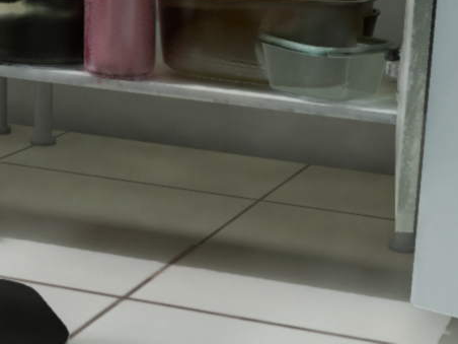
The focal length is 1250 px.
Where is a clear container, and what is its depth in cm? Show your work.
Pixel: (309, 77)
Opposite edges: (266, 67), (384, 68)
Span in pixels = √((384 - 266)² + (68 - 67)²) = 118 px
Real span ≈ 14.5 cm
Distance = focal length · real span / span in pixels = 1250 · 14.5 / 118 = 153.6 cm
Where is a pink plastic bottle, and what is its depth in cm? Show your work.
Pixel: (115, 6)
Opposite edges: (84, 28), (155, 28)
Span in pixels = 155 - 84 = 71 px
Real span ≈ 8.8 cm
Distance = focal length · real span / span in pixels = 1250 · 8.8 / 71 = 154.9 cm
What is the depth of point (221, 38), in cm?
154.2
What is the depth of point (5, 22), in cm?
157.8
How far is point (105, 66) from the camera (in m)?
1.541
